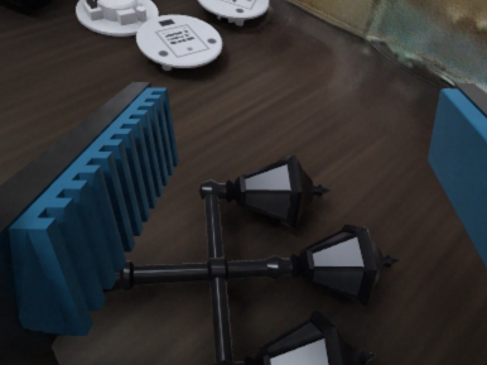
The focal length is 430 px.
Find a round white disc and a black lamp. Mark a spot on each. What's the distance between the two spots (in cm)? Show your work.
Round white disc: at (188, 35), depth ≈ 20.1 cm
Black lamp: at (348, 267), depth ≈ 13.1 cm
Offset across the image ≈ 11.8 cm
Depth offset = 20.1 - 13.1 = 7.0 cm
Straight-line distance = √(offset across the image² + depth offset²) = √(11.8² + 7.0²) = 13.7 cm
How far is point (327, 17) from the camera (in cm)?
25.4
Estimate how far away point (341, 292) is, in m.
0.14
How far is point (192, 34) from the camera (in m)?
0.20
